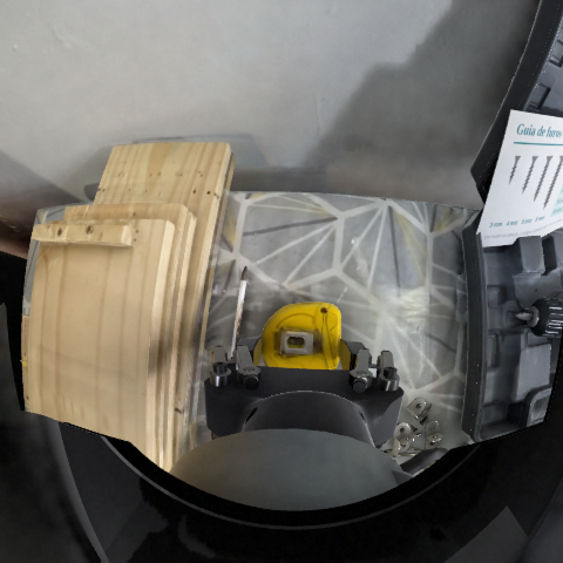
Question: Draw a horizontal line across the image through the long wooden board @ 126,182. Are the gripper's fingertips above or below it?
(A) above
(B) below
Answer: (B)

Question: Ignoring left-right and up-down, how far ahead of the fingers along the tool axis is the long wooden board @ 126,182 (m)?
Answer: 0.013 metres.

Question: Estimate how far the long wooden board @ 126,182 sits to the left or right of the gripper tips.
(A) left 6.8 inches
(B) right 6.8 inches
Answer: (A)

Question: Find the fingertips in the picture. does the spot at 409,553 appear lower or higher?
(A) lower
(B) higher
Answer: (A)

